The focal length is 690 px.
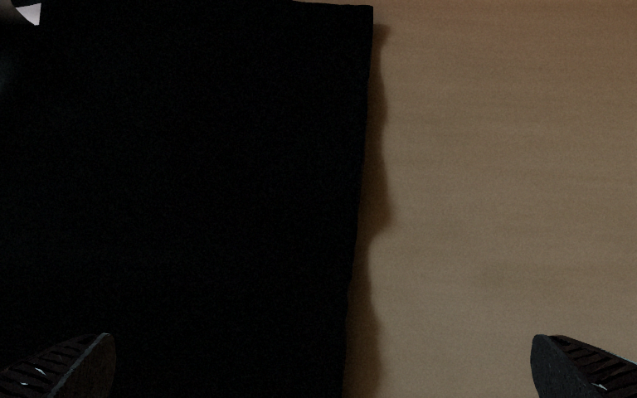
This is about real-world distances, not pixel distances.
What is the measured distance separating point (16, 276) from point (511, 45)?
243 millimetres

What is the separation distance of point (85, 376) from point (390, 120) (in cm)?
19.6

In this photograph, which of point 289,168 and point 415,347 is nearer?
point 415,347

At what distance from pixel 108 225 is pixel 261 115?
0.081 metres

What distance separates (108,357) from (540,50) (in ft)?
0.856

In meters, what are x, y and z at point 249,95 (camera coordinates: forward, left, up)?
(0.308, 0.031, 0.046)

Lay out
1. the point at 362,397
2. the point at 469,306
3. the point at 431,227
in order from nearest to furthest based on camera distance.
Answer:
the point at 362,397, the point at 469,306, the point at 431,227

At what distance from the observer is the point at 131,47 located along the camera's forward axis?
12.76 inches

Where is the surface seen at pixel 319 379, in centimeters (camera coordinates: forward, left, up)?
(22.4, 0.0, -5.8)

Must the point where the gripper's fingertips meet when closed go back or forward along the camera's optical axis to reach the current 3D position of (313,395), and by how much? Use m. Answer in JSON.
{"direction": "forward", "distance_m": 0.048}

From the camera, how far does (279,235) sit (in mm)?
259

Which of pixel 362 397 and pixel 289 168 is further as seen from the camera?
pixel 289 168

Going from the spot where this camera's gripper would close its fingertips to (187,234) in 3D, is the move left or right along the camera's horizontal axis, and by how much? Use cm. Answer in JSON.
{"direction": "left", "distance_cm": 5.1}

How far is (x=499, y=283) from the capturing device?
0.254m

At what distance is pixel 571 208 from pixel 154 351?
0.169 meters

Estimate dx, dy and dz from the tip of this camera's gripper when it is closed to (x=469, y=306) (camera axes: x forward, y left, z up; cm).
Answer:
(7.5, -5.3, -1.2)

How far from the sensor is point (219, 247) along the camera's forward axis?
0.838 feet

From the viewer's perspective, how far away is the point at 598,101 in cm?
31.3

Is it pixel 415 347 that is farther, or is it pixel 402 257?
pixel 402 257

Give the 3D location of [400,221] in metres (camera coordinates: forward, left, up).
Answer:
(0.271, -0.032, -0.009)

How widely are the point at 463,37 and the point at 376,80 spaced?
2.13 inches

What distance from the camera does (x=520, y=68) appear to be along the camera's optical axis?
1.068 feet

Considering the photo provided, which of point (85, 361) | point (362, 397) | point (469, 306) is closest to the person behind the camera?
point (85, 361)

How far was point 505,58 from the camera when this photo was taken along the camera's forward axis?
33.0 cm

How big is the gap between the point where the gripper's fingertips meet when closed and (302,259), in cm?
7.9

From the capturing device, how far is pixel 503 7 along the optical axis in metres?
0.354

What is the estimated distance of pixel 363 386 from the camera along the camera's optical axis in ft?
0.753
